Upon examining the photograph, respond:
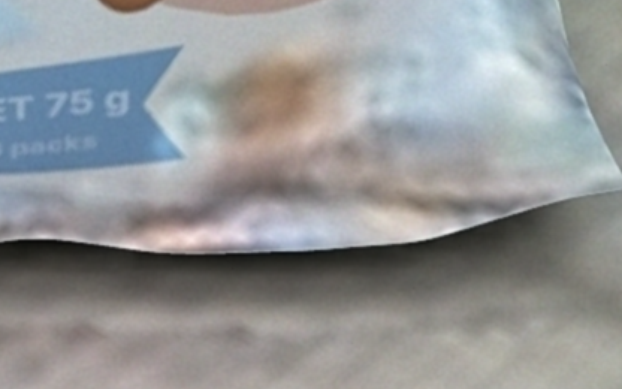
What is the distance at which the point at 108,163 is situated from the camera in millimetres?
475

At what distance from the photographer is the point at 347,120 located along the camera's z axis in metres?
0.48

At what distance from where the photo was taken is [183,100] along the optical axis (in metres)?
0.48

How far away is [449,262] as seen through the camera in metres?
0.48

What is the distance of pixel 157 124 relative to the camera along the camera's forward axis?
1.564 ft

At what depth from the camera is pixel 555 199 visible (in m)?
0.47

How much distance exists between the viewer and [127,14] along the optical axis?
18.95 inches
